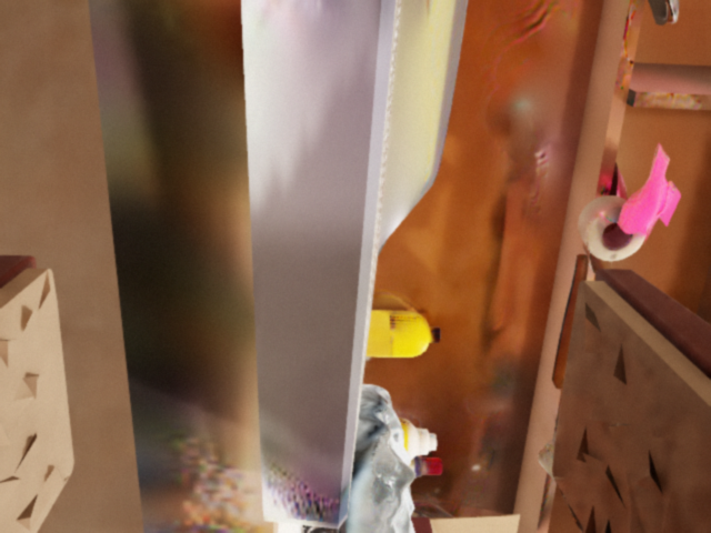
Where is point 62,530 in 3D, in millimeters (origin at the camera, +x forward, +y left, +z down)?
(1230, 519, 468)

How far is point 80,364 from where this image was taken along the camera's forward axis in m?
1.093

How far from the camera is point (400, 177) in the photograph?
0.208 m

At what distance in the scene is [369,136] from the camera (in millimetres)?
82

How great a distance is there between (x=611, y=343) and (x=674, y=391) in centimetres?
1.1

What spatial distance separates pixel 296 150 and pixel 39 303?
0.115 ft

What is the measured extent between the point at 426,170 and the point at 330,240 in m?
0.144

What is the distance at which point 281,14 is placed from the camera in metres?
0.075

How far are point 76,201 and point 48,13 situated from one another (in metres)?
0.251

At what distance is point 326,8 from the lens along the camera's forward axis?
7.4cm

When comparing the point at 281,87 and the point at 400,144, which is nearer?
the point at 281,87

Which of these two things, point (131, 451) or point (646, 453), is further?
point (131, 451)

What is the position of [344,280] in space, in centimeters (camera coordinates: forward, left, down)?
(9.5, 0.1, 0.2)

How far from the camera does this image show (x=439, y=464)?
114.3 centimetres

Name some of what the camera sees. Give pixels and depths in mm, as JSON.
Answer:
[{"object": "pink cloth", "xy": [659, 200], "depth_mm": 805}, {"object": "white roll", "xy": [616, 251], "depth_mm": 818}]

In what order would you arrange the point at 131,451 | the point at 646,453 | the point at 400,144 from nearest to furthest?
1. the point at 646,453
2. the point at 400,144
3. the point at 131,451

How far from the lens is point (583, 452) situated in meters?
0.064

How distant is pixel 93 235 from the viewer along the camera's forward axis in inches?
39.59
